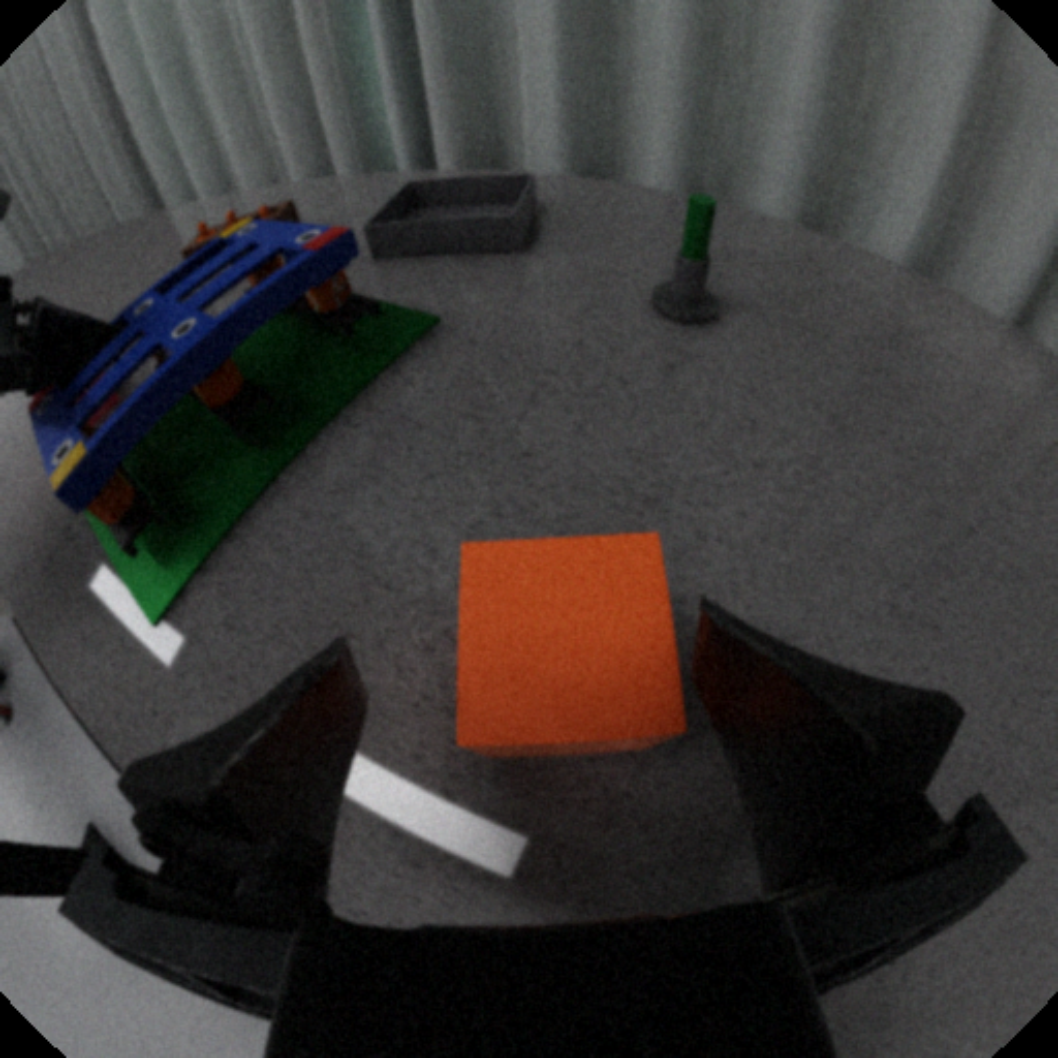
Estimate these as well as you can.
nearer item, the bin vs the orange block near column 579, row 658 ... orange block
the orange block near column 579, row 658 real width (mm) ... 58
